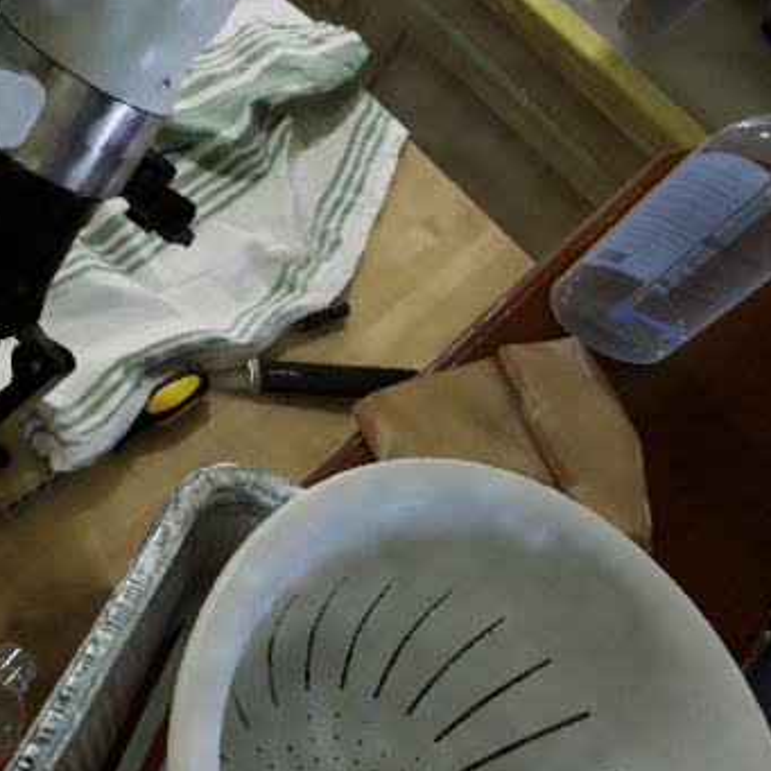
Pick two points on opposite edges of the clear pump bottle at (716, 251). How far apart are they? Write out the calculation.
Physical size ~ 9.7 cm
Endpoints: (662, 179), (748, 293)
Size in the image = sqrt((748 - 662)**2 + (293 - 179)**2) = 143 px
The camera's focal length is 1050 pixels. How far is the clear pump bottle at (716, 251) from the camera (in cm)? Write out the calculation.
Depth = focal length * physical size / size in the image = 1050 * 9.7 / 143 = 71.2 cm
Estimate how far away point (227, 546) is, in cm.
53.8
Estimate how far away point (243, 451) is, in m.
0.796
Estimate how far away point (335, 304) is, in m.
0.888
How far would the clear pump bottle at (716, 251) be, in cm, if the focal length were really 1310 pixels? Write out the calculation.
Depth = focal length * physical size / size in the image = 1310 * 9.7 / 143 = 88.9 cm
